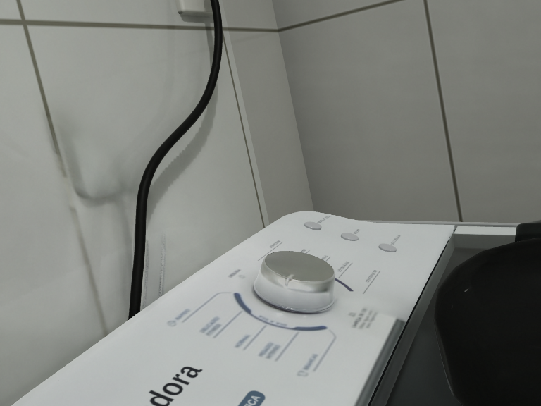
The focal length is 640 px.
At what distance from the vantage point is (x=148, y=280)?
0.553m

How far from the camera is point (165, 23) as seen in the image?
629 mm

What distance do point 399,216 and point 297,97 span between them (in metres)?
0.218

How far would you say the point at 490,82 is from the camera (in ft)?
2.621

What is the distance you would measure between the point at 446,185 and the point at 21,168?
0.576 m

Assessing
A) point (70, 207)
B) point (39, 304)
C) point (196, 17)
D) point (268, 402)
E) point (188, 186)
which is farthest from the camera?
point (196, 17)

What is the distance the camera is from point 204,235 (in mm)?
647

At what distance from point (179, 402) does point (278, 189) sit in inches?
20.14

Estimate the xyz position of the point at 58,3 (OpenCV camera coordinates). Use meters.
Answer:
(-0.163, -0.154, 0.494)

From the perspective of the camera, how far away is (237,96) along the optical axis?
751 mm

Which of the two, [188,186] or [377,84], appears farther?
[377,84]

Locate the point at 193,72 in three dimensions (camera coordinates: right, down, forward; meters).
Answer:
(-0.080, -0.135, 0.666)

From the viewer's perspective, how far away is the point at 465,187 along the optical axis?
2.755 ft

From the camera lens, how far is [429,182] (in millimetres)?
857

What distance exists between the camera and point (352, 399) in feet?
1.140

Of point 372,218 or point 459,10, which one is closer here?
point 459,10

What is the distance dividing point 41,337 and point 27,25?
0.730ft
